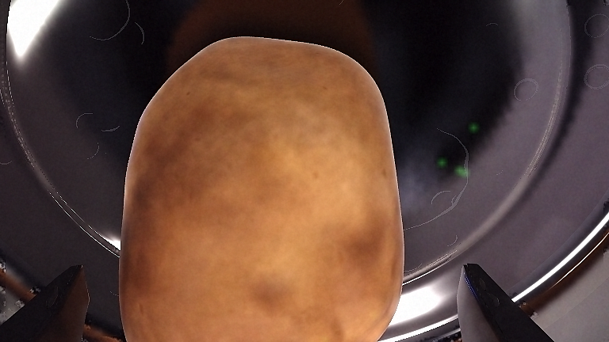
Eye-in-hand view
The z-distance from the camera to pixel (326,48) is 14.2 cm.
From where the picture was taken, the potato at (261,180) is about 12.1 cm away.
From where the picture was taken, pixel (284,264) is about 12.6 cm away.
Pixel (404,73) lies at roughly 16.5 cm from the camera.
